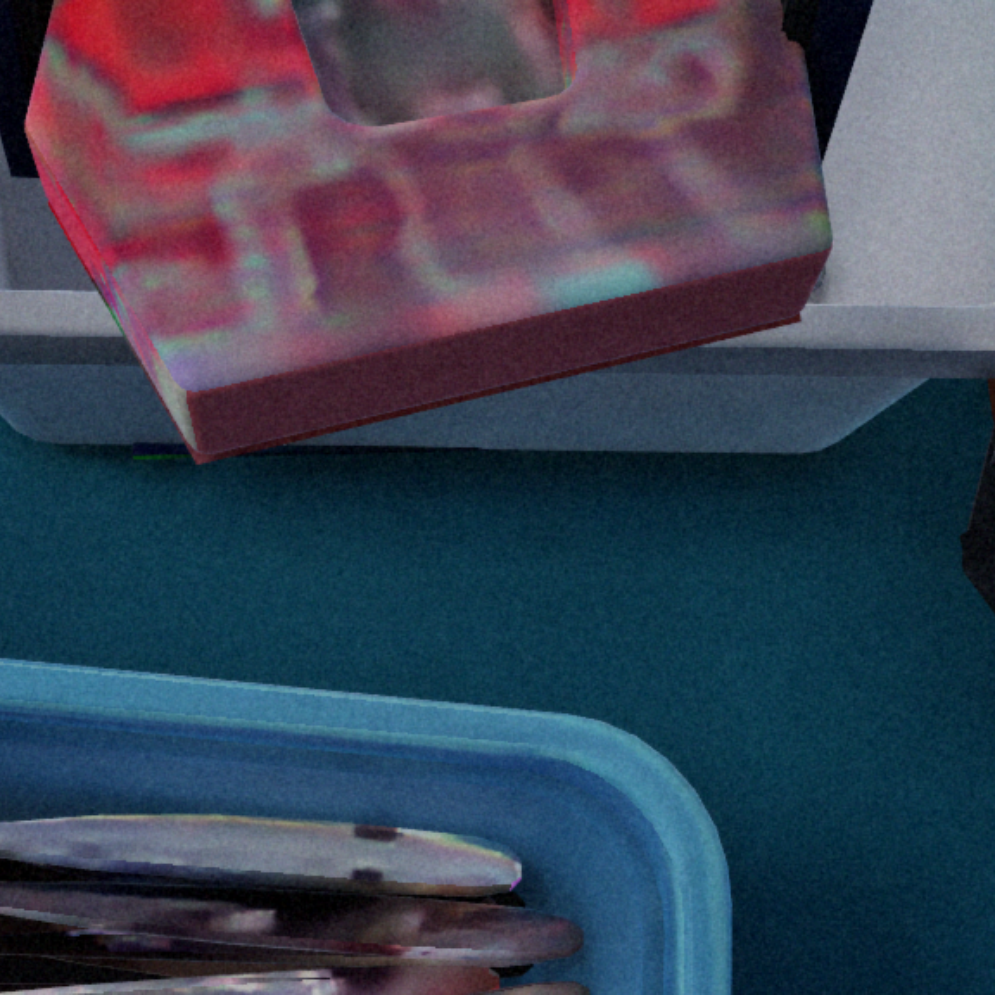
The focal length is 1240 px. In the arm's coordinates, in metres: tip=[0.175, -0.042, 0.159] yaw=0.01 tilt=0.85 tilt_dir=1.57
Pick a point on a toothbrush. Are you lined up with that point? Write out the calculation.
Toothbrush: pixel (325, 931)
Spot straight below the gripper: (407, 763)
Gap right in the image ≈ -0.016 m
Gap up in the image ≈ -0.030 m
Image right, in the arm's axes = (cos(yaw), sin(yaw)) = (cos(0.01), sin(0.01)) = (1.000, 0.010)
Image up, in the arm's axes = (-sin(yaw), cos(yaw)) = (-0.010, 1.000)
Move = gap right × image right + gap up × image up = -0.016 × (1.000, 0.010) + (-0.030) × (-0.010, 1.000) = (-0.016, -0.030) m
Goal = tip + move = (0.175, -0.042) + (-0.016, -0.030) = (0.159, -0.072) m
Distance to move = √((-0.016)² + (-0.030)²) = 0.034 m
Lined up (within 0.02 m)? 0.034 ≥ 0.02, so no
